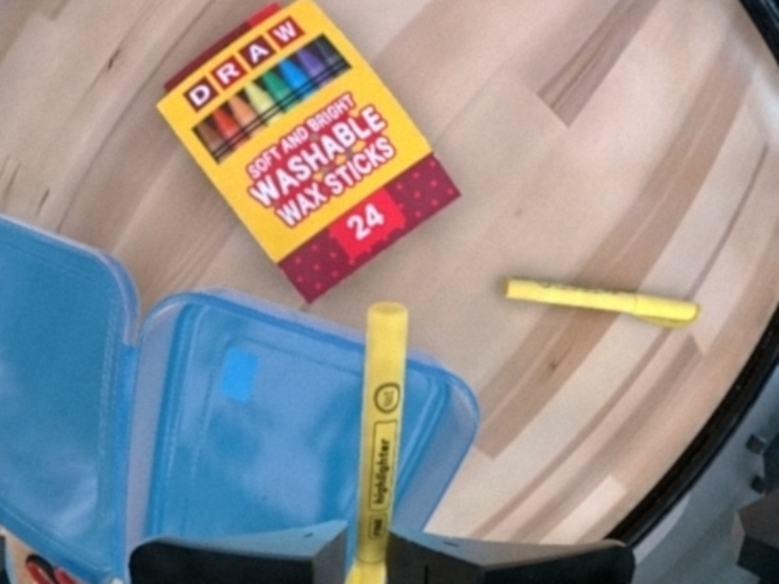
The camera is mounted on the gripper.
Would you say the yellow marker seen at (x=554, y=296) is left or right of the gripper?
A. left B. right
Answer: B. right
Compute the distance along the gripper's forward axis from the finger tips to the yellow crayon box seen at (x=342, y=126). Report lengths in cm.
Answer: 1.1 cm
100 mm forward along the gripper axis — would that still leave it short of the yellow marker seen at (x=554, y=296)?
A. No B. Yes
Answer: A. No
